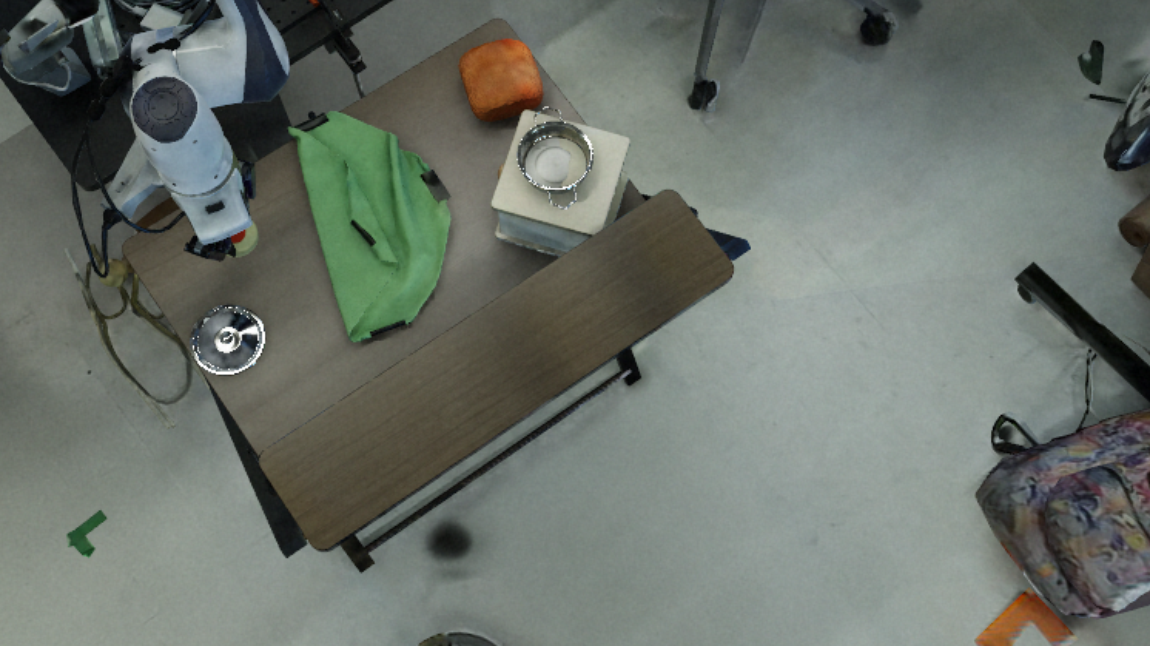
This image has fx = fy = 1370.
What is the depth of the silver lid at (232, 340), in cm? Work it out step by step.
True span ≈ 9.9 cm
Edges: (189, 340), (265, 340)
Span in pixels = 265 − 189 = 76 px
Depth = focal length × true span ÷ span in pixels = 1370 × 9.9 ÷ 76 = 178.5 cm
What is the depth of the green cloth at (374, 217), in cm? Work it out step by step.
True span ≈ 18.9 cm
Edges: (317, 234), (451, 196)
Span in pixels = √((451 − 317)² + (234 − 196)²) = 139 px
Depth = focal length × true span ÷ span in pixels = 1370 × 18.9 ÷ 139 = 186.3 cm
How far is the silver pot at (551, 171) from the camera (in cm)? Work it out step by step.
True span ≈ 10.0 cm
Edges: (530, 183), (582, 131)
Span in pixels = √((582 − 530)² + (183 − 131)²) = 74 px
Depth = focal length × true span ÷ span in pixels = 1370 × 10.0 ÷ 74 = 185.1 cm
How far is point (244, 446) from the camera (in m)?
2.00
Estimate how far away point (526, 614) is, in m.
2.44
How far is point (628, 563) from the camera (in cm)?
247.4
